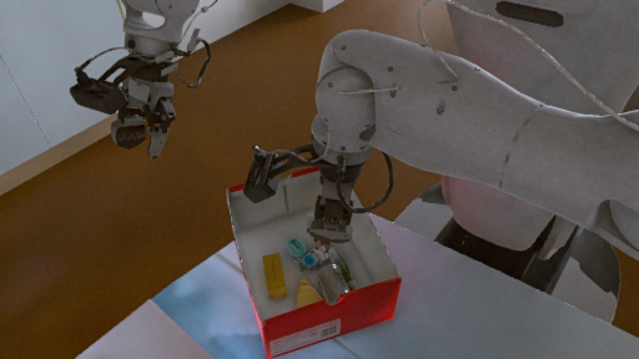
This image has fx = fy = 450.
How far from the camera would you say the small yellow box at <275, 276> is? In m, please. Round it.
0.7
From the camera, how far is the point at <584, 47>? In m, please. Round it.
0.5
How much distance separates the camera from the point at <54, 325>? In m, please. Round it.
1.5
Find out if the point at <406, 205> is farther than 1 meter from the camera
yep
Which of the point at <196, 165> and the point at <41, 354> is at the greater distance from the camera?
point at <196, 165>
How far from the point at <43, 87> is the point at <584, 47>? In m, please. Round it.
2.1
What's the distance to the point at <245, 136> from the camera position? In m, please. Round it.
2.3
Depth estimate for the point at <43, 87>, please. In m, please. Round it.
1.9
